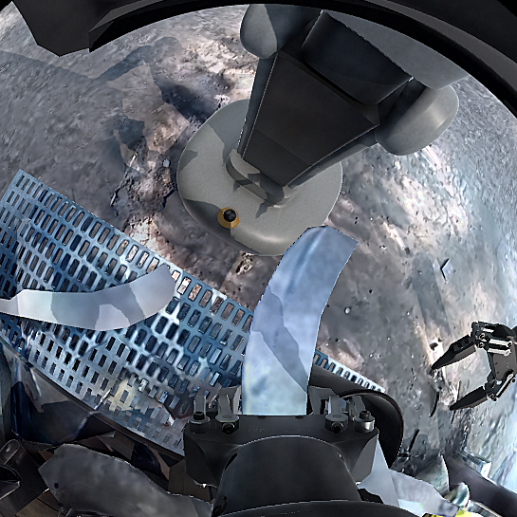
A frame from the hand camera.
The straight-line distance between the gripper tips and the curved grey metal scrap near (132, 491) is 28.1 centimetres.
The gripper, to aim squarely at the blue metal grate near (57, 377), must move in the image down.
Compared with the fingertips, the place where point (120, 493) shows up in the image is lower.
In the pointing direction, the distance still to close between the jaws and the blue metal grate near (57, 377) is 12.0 centimetres.
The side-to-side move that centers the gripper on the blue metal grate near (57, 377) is 36.7 centimetres to the left.
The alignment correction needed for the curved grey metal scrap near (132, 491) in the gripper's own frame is 19.4 centimetres to the left and 19.4 centimetres down.
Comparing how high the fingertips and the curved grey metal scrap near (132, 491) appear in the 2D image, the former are higher.
